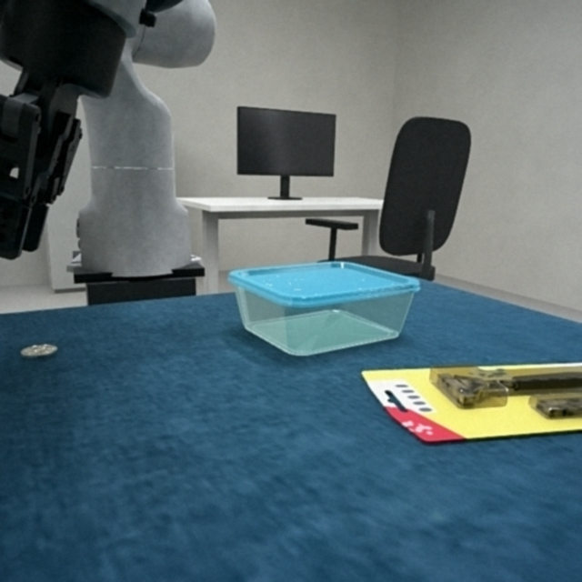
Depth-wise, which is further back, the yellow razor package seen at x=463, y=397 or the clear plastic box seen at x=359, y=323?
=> the clear plastic box
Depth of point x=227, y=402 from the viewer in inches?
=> 13.0 inches
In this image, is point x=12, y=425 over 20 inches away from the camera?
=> no
